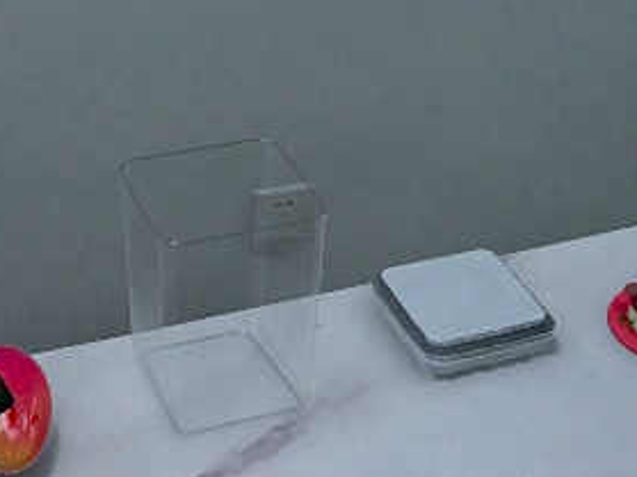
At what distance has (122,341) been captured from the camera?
3.496 feet

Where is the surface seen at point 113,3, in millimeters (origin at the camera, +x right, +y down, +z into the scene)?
(-254, -290, 1709)

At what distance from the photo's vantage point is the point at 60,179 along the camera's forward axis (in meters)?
1.811

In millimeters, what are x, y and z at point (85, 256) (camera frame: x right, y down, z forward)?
(-320, 25, 1889)

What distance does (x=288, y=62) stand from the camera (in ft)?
6.056

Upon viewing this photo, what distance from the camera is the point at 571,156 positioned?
211.9cm

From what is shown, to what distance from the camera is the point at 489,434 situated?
38.83 inches

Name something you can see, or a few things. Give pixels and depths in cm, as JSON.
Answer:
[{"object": "clear square container", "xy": [195, 322], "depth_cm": 91.1}]

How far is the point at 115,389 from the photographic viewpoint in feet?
3.335

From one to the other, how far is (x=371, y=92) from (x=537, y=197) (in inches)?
14.69

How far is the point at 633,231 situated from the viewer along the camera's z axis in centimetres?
122.4

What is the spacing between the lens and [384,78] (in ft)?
6.286
